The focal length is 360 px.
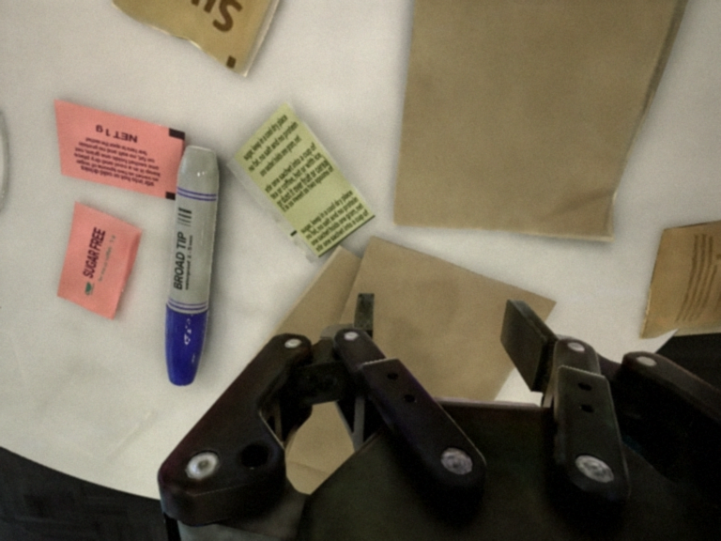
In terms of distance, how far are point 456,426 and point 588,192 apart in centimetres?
15.2

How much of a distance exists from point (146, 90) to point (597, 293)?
0.254 metres

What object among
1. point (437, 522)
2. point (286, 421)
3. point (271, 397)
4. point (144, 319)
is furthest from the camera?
point (144, 319)

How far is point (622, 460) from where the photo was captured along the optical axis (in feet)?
0.227

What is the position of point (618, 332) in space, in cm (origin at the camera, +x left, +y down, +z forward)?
(-14.7, 3.5, 20.5)

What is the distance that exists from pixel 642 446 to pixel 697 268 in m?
0.130

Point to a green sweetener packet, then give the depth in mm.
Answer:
(307, 207), 185 mm

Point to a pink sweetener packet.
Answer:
(110, 135)

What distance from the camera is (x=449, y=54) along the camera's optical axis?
6.24 inches

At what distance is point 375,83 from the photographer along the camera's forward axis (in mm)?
167

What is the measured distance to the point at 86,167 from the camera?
0.185 m

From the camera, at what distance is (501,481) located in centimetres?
7.1

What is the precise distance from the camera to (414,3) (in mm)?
156

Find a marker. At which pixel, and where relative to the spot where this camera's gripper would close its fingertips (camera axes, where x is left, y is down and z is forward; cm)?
[184,286], offset (12.7, -1.1, 1.8)

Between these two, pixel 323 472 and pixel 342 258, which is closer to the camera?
pixel 342 258

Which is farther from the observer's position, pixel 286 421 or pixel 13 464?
pixel 13 464

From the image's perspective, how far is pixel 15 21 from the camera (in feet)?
0.542

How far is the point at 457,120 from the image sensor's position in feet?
0.552

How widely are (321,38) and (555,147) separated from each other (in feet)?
0.391

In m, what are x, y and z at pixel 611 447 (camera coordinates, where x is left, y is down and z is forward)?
(-0.050, 0.035, 0.072)
